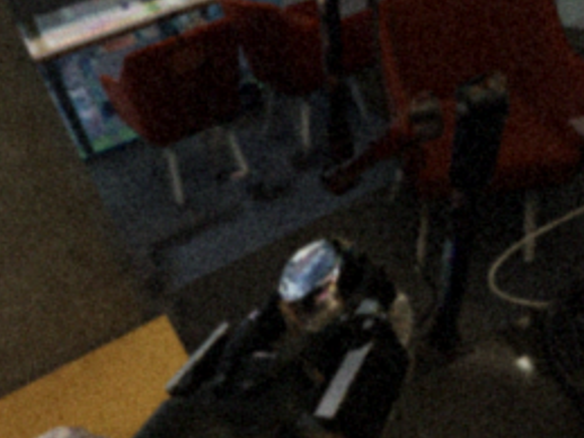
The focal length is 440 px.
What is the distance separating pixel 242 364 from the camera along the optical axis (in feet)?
0.768

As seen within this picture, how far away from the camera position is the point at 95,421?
0.470 meters

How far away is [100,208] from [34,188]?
7.9 cm

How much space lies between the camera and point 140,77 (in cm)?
173.1

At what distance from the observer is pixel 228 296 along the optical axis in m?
1.640

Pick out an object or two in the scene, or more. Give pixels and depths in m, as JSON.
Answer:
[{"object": "chair", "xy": [167, 80], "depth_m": 1.804}]

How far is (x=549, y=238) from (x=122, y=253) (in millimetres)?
1622

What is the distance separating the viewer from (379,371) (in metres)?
0.184

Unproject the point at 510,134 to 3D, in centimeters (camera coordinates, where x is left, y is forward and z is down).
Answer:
(-63.3, 147.0, -23.1)

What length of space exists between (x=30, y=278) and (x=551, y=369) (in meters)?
0.535

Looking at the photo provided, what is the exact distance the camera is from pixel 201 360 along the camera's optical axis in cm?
26.3

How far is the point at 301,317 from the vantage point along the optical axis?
0.243 metres

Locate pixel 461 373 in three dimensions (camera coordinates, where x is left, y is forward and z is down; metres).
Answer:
(-0.140, 0.384, 0.139)

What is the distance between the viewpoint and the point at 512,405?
357 mm
